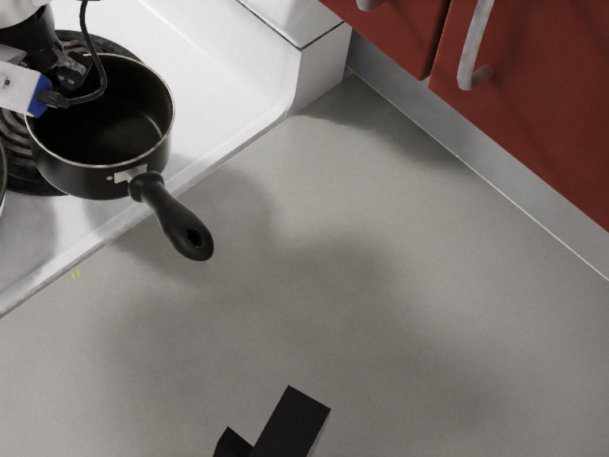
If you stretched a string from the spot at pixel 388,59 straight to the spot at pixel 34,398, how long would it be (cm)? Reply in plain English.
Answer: Roughly 52 centimetres.
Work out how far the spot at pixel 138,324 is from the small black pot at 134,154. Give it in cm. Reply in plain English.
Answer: 17 centimetres
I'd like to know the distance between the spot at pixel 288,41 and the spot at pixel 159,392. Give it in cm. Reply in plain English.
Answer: About 39 centimetres, straight-line.
